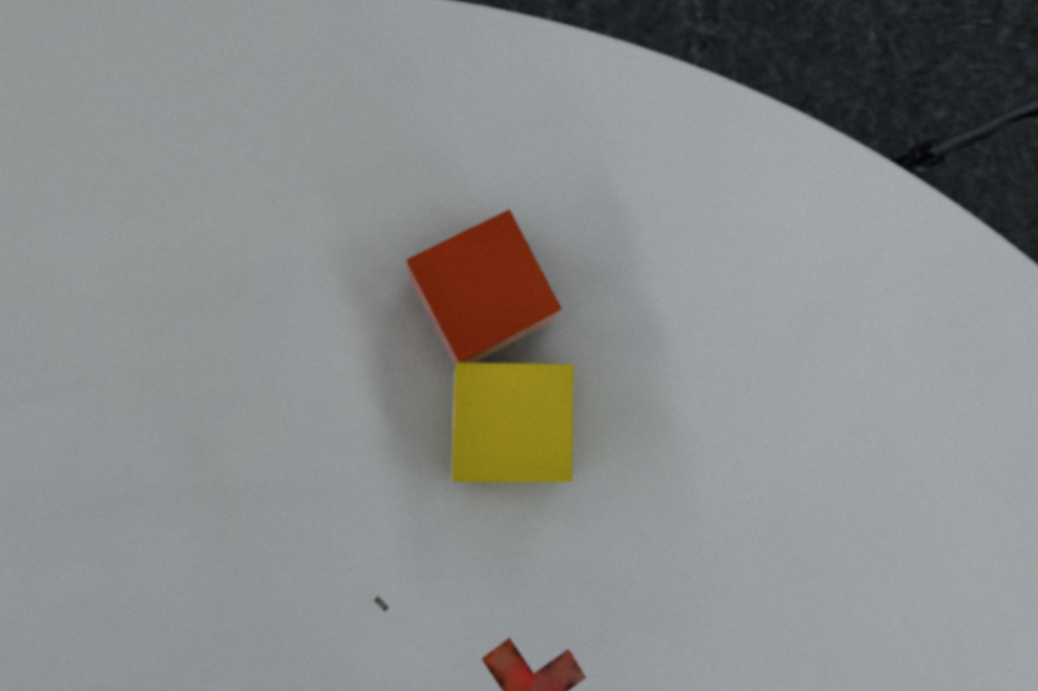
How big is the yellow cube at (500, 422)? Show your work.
Physical size ~ 5.0 cm
Edges: (452, 422), (573, 422)
Apparent size = 573 - 452 = 121 px
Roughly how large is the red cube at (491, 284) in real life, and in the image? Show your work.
Physical size ~ 5.4 cm
Edges: (428, 317), (536, 262)
Apparent size = sqrt((536 - 428)**2 + (317 - 262)**2) = 121 px
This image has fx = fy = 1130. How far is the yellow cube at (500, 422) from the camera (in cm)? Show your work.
Depth = focal length * physical size / apparent size = 1130 * 5.0 / 121 = 46.7 cm
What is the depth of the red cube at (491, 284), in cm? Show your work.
Depth = focal length * physical size / apparent size = 1130 * 5.4 / 121 = 50.4 cm
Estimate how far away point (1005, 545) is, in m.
0.558
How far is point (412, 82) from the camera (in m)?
0.543
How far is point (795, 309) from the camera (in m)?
0.560
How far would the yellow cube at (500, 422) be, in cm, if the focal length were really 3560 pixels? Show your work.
Depth = focal length * physical size / apparent size = 3560 * 5.0 / 121 = 147.1 cm
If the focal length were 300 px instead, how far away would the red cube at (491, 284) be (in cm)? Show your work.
Depth = focal length * physical size / apparent size = 300 * 5.4 / 121 = 13.4 cm
